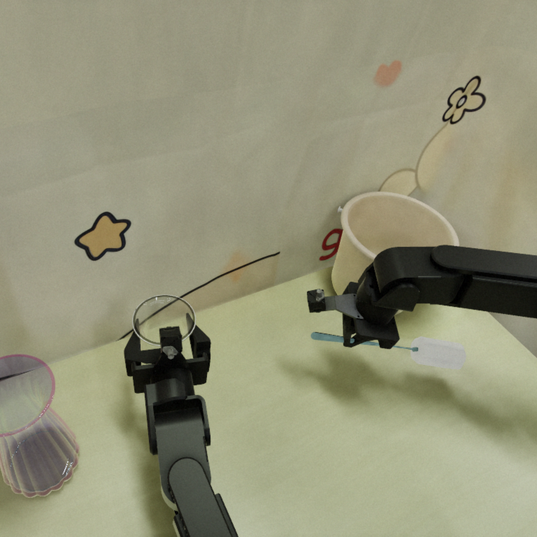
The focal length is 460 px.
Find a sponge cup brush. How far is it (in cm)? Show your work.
Pixel: (455, 352)
Endpoints: (427, 364), (431, 338)
Apparent size = √((431 − 427)² + (364 − 338)²) = 26 px
True size ≈ 4.4 cm
Distance from the camera = focal length × true size ÷ apparent size = 460 × 4.4 ÷ 26 = 77.8 cm
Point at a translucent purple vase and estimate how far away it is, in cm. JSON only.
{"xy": [15, 407], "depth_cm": 61.2}
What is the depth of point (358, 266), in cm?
83.9
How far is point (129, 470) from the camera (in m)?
0.686
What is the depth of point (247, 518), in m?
0.656
